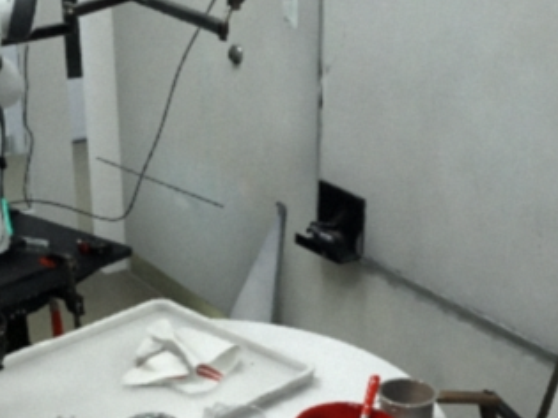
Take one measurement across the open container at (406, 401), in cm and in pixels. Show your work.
Real size ≈ 9.3 cm
Edge pixels: (377, 401), (433, 416)
Apparent size = √((433 - 377)² + (416 - 401)²) = 58 px
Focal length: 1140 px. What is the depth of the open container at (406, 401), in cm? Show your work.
Depth = focal length × real size / apparent size = 1140 × 9.3 / 58 = 182.8 cm
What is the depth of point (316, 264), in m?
3.265
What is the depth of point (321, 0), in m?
2.939
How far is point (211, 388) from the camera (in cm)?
203.1
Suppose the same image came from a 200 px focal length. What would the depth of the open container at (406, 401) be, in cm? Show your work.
Depth = focal length × real size / apparent size = 200 × 9.3 / 58 = 32.1 cm
